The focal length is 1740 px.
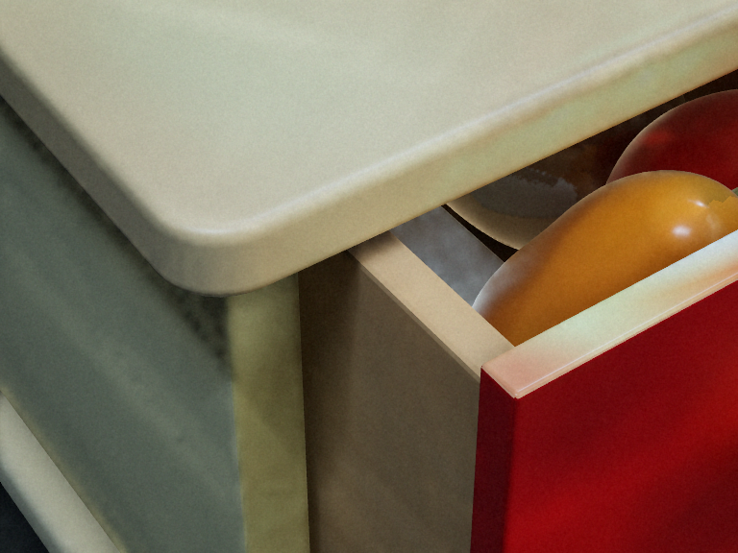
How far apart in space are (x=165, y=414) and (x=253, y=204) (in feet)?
0.183

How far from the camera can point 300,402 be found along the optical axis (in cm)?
19.9

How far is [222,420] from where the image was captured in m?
0.197

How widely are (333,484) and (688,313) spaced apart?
5.7cm

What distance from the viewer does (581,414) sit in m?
0.167

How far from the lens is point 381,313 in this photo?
0.581 ft

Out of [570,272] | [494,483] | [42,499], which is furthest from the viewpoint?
[42,499]

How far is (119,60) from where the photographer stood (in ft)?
0.599

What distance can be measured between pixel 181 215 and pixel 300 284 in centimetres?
3.0

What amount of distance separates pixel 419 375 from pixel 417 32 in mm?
38

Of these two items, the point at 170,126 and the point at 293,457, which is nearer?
the point at 170,126

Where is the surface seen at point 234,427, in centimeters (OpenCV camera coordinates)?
(-1.5, 1.7, 19.5)

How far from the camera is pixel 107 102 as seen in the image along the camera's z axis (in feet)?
0.581

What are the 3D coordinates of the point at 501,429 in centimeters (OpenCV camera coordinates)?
(1.2, 1.4, 16.4)

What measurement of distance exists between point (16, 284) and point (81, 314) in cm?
2.6

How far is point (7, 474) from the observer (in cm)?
27.7

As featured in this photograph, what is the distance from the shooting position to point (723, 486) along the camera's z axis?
7.70 inches

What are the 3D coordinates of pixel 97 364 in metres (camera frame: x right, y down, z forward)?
(-0.036, 0.012, 0.231)

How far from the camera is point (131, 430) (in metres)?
0.230

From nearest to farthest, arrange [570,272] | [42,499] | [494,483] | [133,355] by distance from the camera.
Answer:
1. [494,483]
2. [570,272]
3. [133,355]
4. [42,499]

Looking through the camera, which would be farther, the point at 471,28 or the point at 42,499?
the point at 42,499

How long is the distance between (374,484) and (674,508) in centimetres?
3.3

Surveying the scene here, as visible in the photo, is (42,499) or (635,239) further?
(42,499)
